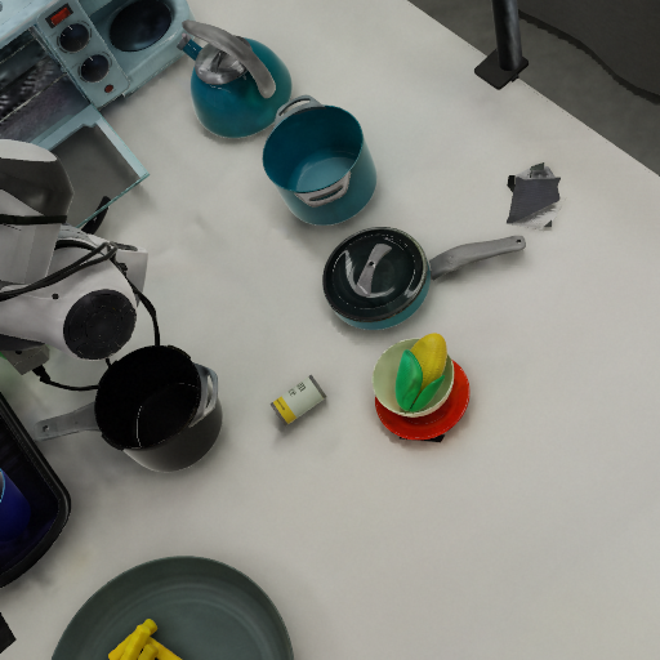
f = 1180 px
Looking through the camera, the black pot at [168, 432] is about 1.25 meters away.
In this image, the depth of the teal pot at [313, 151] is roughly 1.35 meters.
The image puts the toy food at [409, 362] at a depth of 1.13 meters.
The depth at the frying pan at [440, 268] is 1.23 meters.
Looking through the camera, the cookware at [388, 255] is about 1.24 meters away.
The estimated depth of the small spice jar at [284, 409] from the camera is 1.19 meters.
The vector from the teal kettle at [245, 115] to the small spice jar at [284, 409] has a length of 0.38 meters.
